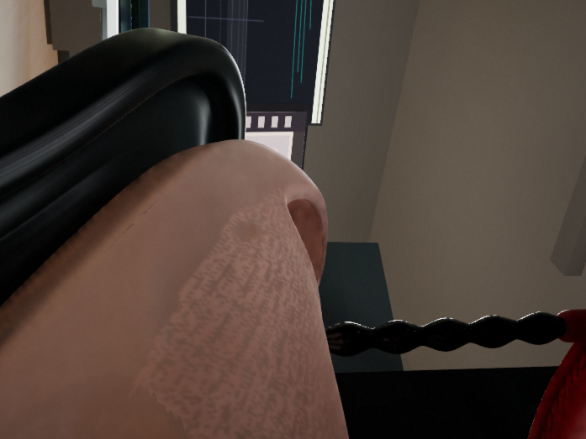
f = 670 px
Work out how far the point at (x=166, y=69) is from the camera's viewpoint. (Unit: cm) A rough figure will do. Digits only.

19

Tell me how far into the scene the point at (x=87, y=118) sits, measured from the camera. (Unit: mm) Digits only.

163

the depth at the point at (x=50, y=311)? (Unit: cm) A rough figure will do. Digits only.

13

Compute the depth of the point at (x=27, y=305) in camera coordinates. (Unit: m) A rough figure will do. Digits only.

0.13

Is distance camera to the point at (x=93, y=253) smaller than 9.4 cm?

no

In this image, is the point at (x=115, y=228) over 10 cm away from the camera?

yes

